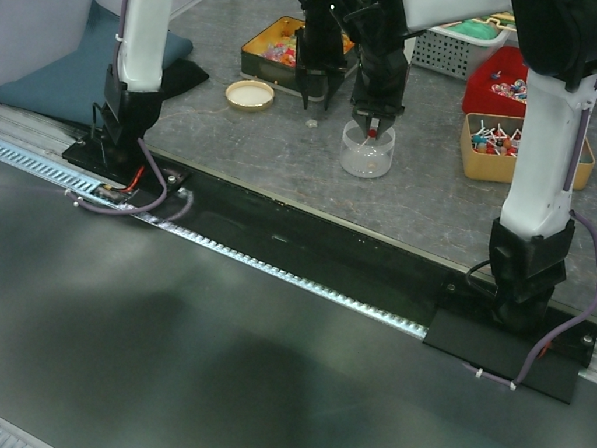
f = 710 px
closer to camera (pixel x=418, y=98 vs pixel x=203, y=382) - pixel x=203, y=382
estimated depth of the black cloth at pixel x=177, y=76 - 50.2 in
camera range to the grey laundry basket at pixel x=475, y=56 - 50.4 in
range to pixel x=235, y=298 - 35.6 in
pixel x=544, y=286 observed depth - 32.9 in
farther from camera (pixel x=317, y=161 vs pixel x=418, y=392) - pixel x=317, y=161
